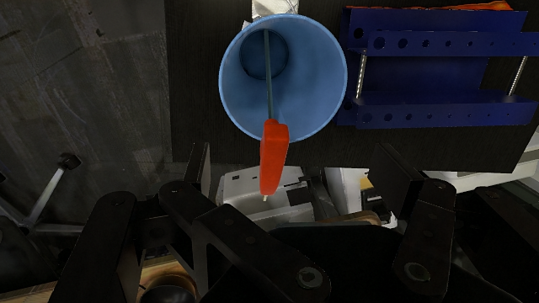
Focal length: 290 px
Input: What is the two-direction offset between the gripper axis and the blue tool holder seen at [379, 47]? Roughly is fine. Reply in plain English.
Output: 12 cm right and 4 cm up, then it's aligned.
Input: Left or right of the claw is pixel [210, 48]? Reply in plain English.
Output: Left, as far as I can tell.
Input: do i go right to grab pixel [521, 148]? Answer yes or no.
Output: Yes.
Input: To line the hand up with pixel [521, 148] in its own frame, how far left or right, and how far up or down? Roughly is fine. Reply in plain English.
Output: The alignment correction needed for pixel [521, 148] in the end effector's frame is 38 cm right and 11 cm down.
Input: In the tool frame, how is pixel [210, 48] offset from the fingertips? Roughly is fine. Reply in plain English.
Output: In the end effector's frame, the offset from the fingertips to pixel [210, 48] is 6 cm left, 4 cm up and 19 cm forward.
